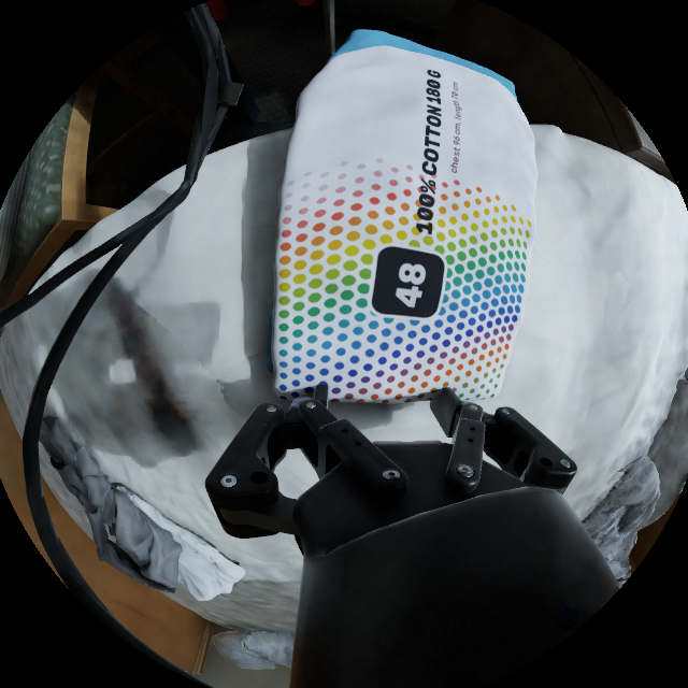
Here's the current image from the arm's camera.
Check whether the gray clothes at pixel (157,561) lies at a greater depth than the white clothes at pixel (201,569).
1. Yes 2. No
2. No
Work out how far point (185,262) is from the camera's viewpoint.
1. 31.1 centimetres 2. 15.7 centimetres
2. 15.7 centimetres
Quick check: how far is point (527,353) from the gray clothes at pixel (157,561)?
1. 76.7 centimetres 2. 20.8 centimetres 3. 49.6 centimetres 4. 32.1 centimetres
3. 49.6 centimetres
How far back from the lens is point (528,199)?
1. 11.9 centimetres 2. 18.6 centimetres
1. 11.9 centimetres
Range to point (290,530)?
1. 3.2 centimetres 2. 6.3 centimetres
2. 6.3 centimetres
